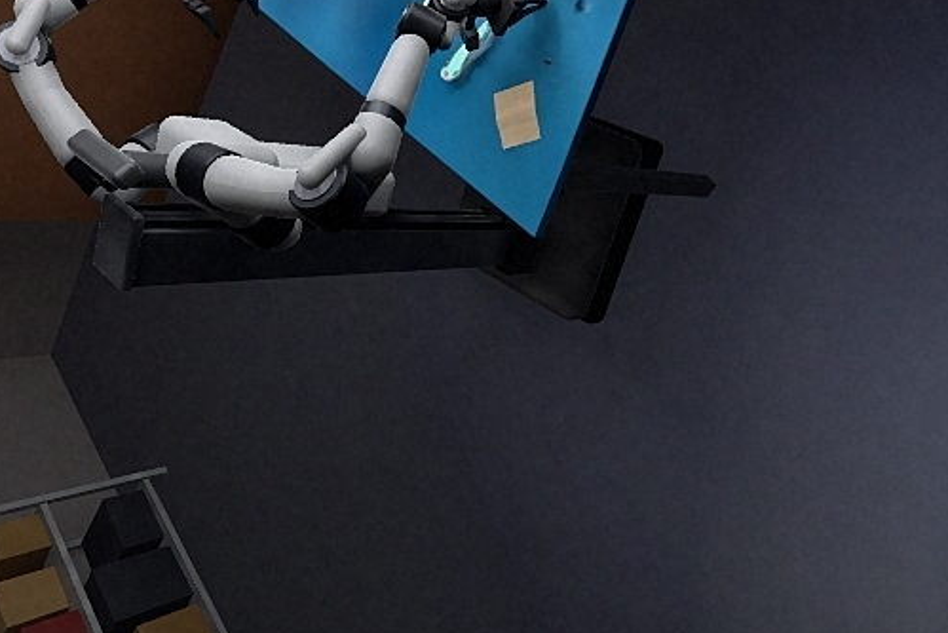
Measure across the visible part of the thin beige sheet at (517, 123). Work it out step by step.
Real span ≈ 9.8 cm
Endpoints: (512, 87), (520, 144)
Span in pixels = √((520 − 512)² + (144 − 87)²) = 58 px
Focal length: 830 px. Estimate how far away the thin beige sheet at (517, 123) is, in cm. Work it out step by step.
Depth = focal length × real span / span in pixels = 830 × 9.8 / 58 = 140.2 cm
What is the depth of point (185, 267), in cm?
139.4
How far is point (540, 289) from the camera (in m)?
2.082
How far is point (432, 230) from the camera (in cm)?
180.9
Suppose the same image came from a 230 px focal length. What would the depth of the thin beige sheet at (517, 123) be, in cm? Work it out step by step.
Depth = focal length × real span / span in pixels = 230 × 9.8 / 58 = 38.9 cm
